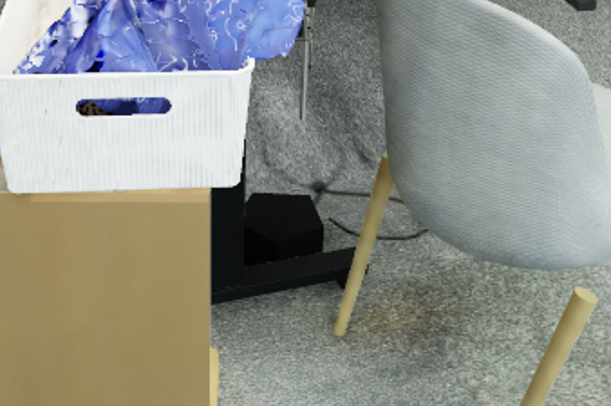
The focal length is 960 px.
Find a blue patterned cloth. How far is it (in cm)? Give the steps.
Position in the image: (239, 22)
Endpoints: (67, 10), (305, 5)
Size in the image = √((305 − 67)² + (10 − 5)²) = 238 px
Actual size ≈ 27.5 cm
Depth = focal length × actual size ÷ size in the image = 960 × 27.5 ÷ 238 = 110.9 cm
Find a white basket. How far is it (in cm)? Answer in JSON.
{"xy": [176, 143], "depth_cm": 105.4}
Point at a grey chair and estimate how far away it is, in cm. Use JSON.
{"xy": [554, 183], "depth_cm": 136.8}
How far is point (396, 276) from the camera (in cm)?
203.7
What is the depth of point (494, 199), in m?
1.400
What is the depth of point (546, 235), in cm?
141.8
